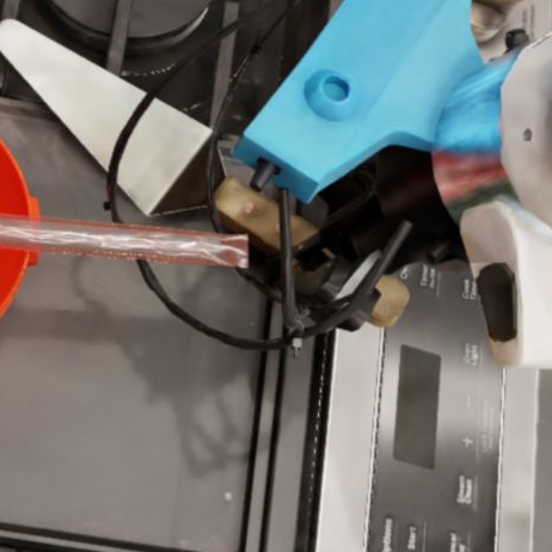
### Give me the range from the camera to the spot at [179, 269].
812 mm

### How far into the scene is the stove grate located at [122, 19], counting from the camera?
854 mm

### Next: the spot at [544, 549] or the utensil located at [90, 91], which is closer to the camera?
The utensil located at [90, 91]

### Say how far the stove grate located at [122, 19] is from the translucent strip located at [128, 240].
188 mm

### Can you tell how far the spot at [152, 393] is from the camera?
783 mm

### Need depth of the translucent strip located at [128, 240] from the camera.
713 mm

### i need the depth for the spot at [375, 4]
644 mm

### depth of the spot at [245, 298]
817 mm

